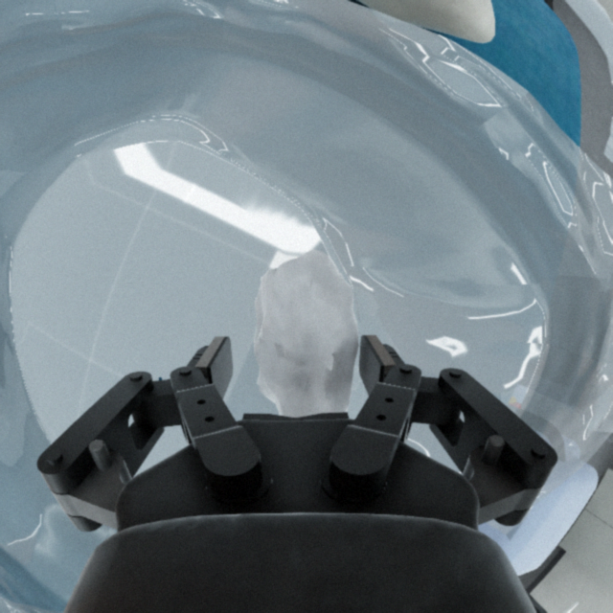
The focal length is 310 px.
Prompt: If I drew a straight line from the spot at pixel (329,420) to the spot at pixel (284,377), how long would it be, in centimeters? Say it as you would aloud.
Response: five centimetres

Prompt: what is distance of the spot at pixel (448,398) to the camera
I need it in centimeters. Say it as you would aloud.
Response: ten centimetres

Prompt: What's the z-distance of the spot at pixel (140,459) from the camera, in centimeters? Say it as you would aloud.
Response: nine centimetres

Prompt: How far back from the lens is the spot at pixel (329,420), in centimeters? Say it as you would aloud.
Response: eight centimetres

Prompt: Which one's further back, the spot at pixel (123,470) or the spot at pixel (284,377)?
Response: the spot at pixel (284,377)

Prompt: Need depth of the spot at pixel (344,387) from the camera. I need it in centimeters. Say it as you would aloud.
Response: fourteen centimetres

